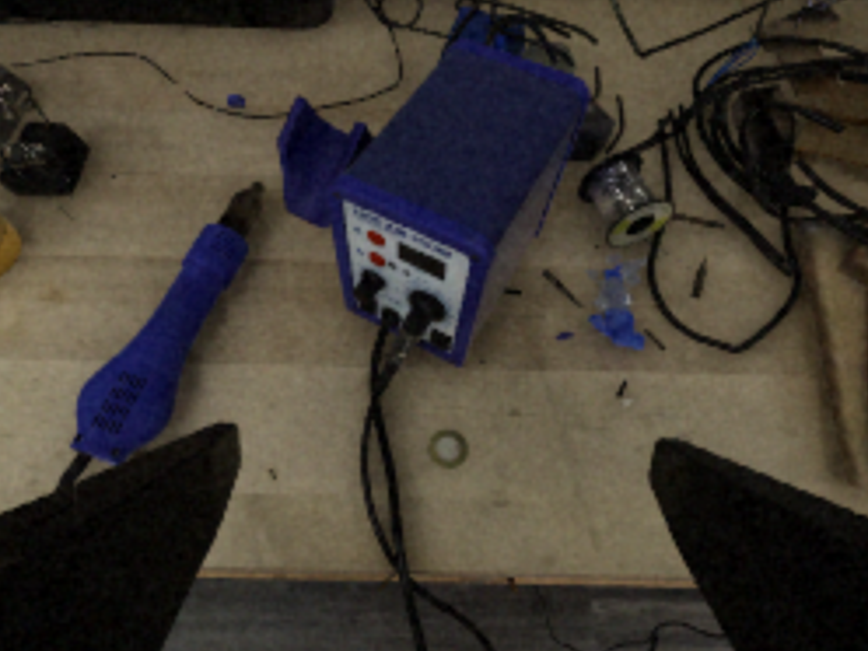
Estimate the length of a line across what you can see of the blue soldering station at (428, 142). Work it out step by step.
Actual size ≈ 19.3 cm
Edge pixels: (346, 307), (479, 42)
Size in pixels = sqrt((479 - 346)^2 + (307 - 42)^2) = 297 px
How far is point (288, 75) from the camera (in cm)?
52.6
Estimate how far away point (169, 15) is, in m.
0.546
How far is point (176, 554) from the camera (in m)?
0.084
